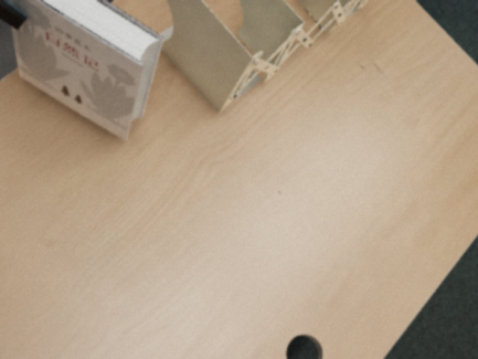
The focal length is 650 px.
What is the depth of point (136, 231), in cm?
80.8
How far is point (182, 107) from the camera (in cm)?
87.3
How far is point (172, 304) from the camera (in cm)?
79.9
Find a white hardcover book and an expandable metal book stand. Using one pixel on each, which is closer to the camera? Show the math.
White hardcover book: at (110, 48), depth ≈ 61.5 cm
Expandable metal book stand: at (190, 49), depth ≈ 82.3 cm
Comparison: 61.5 < 82.3
Answer: white hardcover book
